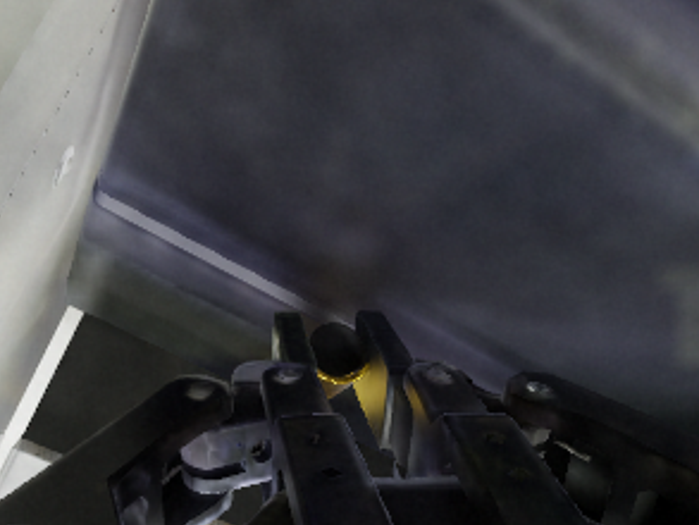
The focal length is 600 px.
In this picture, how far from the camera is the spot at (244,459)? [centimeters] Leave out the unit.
11.5
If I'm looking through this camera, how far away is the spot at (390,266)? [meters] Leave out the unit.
0.171
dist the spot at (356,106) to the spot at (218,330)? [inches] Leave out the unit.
6.0
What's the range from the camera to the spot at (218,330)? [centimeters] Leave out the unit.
25.2
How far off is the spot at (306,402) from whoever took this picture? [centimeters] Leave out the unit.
11.1
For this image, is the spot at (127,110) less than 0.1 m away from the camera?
No
